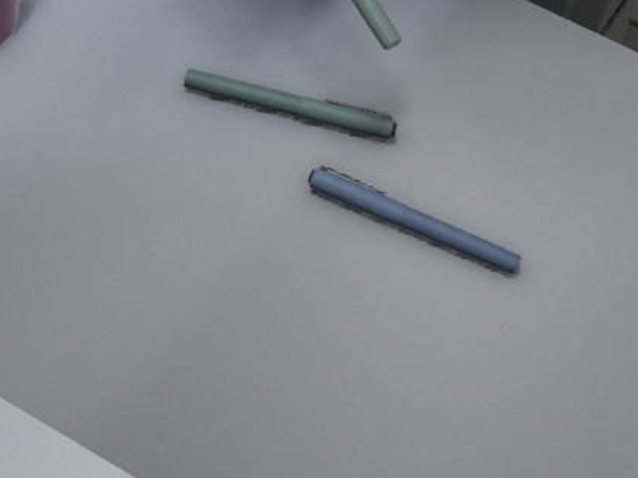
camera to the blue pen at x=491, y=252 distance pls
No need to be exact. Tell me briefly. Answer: Its depth is about 41 inches.
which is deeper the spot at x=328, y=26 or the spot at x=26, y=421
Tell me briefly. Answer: My answer is the spot at x=328, y=26.
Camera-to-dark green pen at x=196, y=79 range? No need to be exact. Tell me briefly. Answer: Approximately 44 inches.
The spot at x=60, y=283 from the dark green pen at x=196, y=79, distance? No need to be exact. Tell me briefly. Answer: It's about 7 inches.
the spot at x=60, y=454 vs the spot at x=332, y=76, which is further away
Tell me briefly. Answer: The spot at x=332, y=76 is deeper.
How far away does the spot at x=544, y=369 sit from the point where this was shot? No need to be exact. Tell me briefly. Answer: Around 40 inches.
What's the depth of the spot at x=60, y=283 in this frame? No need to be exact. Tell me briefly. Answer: Looks like 40 inches.
